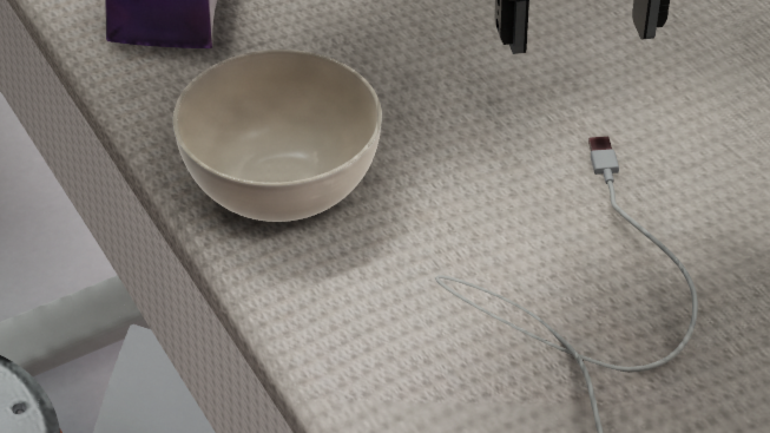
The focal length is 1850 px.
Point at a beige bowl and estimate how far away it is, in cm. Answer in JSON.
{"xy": [287, 110], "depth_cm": 108.1}
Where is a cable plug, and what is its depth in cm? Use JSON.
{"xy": [598, 158], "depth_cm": 107.7}
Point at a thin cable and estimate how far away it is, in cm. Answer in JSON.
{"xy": [670, 358], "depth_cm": 96.1}
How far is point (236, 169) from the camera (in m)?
1.06
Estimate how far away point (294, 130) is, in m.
1.08
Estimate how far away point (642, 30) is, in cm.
98.3
